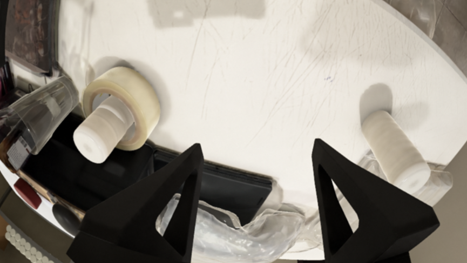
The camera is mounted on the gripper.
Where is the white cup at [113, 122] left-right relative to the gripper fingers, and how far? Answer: Close to 6.9 inches left.
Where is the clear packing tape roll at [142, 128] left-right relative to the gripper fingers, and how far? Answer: Close to 5.8 inches left.
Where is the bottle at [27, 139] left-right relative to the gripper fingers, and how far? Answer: Close to 12.8 inches left.
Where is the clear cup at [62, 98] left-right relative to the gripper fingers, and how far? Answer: Close to 12.0 inches left.
